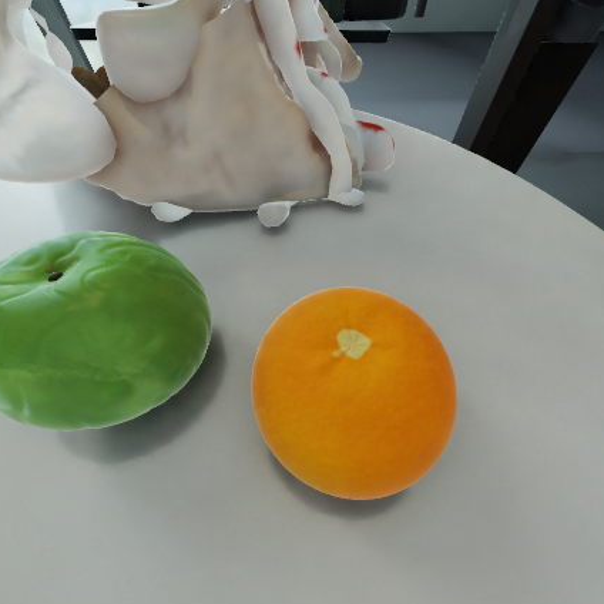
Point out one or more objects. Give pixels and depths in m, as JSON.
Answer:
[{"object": "dark rectangular furniture", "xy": [517, 53], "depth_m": 0.848}, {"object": "green toy fruit", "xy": [131, 351], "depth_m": 0.082}, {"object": "orange fruit", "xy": [386, 412], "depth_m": 0.066}]

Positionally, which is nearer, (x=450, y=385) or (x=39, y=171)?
(x=450, y=385)

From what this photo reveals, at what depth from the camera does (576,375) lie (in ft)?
0.43

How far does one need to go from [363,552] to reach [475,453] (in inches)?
2.35

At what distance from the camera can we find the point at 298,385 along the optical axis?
0.07m

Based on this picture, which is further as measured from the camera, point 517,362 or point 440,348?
point 517,362

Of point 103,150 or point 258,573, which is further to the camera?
point 103,150

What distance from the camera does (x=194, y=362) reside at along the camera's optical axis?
10.7cm

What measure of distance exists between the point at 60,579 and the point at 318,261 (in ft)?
0.59

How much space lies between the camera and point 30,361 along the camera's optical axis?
0.07 meters

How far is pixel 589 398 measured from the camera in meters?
0.12

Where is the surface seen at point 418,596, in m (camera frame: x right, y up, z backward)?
(0.038, -0.096, -0.087)

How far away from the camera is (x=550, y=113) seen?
1020 mm

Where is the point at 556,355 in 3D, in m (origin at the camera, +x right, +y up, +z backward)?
(0.137, -0.028, -0.137)

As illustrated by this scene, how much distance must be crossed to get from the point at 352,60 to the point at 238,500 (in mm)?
453

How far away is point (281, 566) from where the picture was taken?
0.09 m

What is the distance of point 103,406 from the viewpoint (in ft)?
0.28

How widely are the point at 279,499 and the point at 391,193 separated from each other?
9.63 inches
